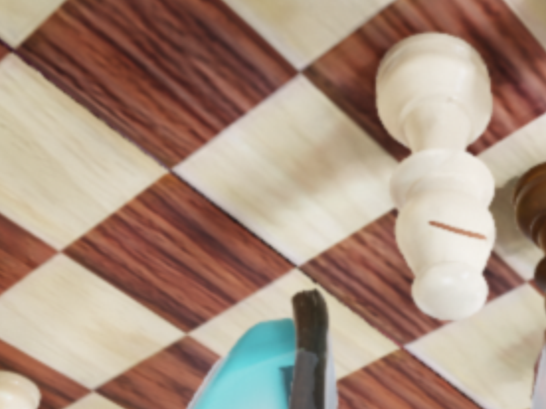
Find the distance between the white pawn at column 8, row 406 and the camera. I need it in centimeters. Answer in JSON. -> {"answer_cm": 18.3}
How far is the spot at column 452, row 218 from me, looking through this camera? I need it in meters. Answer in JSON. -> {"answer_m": 0.096}
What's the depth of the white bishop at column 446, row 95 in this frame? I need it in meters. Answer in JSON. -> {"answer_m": 0.114}
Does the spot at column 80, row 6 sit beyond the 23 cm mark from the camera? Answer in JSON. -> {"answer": false}
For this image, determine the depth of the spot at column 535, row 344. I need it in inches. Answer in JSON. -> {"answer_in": 6.5}
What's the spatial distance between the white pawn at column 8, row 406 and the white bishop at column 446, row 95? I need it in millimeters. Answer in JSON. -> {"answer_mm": 117}
